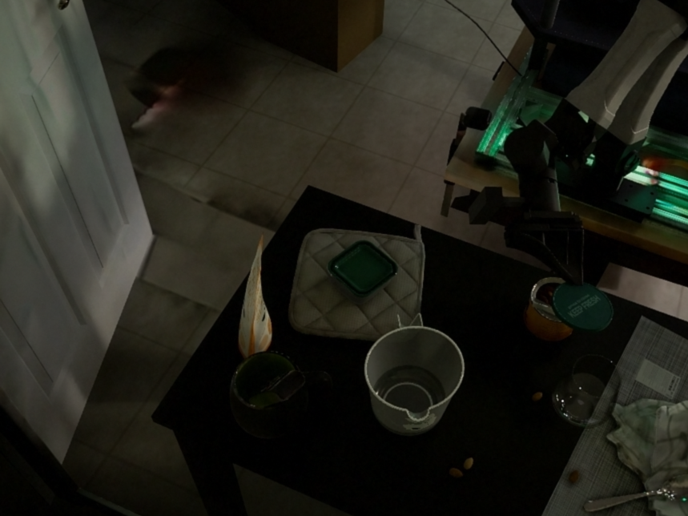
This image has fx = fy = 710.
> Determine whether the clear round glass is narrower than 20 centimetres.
Yep.
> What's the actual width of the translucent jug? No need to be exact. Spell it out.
Thirteen centimetres.
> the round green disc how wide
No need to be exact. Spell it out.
Nine centimetres.
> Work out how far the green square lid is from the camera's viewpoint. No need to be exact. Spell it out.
One hundred fifteen centimetres.
